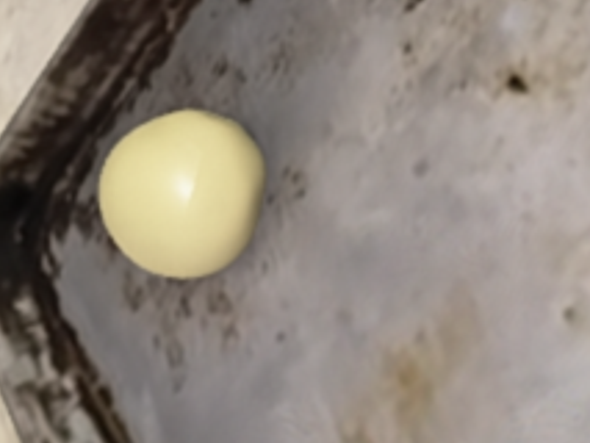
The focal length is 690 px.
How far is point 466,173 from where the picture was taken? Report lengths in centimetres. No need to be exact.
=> About 20 cm.
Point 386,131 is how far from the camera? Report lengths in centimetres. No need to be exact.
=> Roughly 22 cm.
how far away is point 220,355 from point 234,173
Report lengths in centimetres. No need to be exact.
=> Just about 7 cm.
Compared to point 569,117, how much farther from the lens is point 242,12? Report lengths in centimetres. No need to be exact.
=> Around 8 cm, I think.
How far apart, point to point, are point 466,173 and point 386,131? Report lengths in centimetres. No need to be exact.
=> About 3 cm, straight-line.
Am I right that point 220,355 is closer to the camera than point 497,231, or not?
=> no
